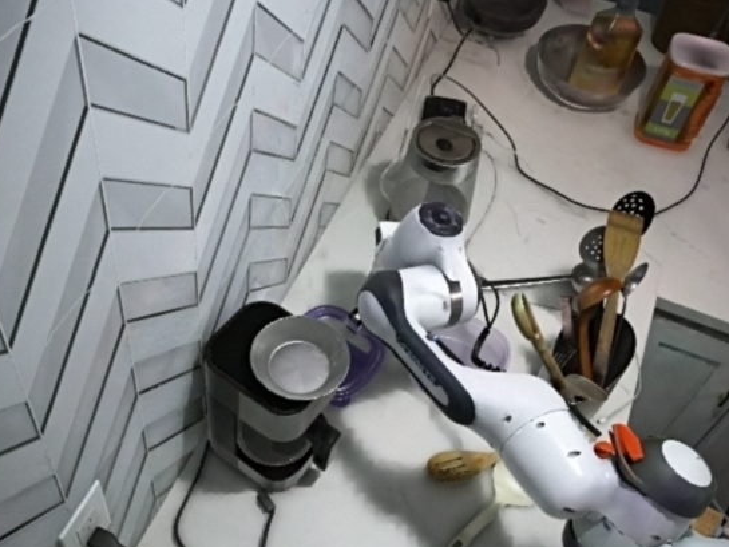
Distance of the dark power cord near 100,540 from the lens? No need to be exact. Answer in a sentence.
The camera is 1.0 m from the dark power cord near 100,540.
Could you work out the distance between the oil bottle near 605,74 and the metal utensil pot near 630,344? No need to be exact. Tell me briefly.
Somewhere around 0.8 m.
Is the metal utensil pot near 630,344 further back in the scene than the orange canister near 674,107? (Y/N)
N
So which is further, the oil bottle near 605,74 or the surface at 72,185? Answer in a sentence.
That would be the oil bottle near 605,74.
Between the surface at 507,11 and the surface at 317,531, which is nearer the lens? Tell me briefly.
Going with the surface at 317,531.
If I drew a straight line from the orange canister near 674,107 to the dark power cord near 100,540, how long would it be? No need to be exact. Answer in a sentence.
I'd say 1.5 m.
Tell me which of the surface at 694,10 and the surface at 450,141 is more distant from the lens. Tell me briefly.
The surface at 694,10, I'd say.
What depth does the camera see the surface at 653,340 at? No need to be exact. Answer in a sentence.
I'd estimate 1.8 m.
